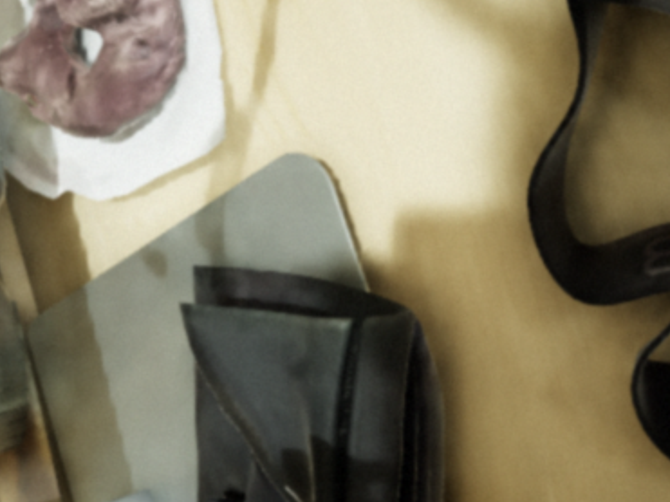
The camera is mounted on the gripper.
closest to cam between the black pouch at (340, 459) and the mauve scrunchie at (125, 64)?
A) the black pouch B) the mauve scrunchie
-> A
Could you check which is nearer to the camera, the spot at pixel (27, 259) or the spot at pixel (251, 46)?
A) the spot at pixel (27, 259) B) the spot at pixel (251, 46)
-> B
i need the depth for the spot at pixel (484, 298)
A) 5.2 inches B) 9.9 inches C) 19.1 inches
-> B
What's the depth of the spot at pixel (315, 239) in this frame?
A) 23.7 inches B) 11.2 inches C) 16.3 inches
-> B
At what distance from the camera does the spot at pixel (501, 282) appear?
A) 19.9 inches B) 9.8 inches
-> B
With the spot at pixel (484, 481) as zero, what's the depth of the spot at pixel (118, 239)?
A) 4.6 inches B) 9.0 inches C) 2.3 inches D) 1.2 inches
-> A
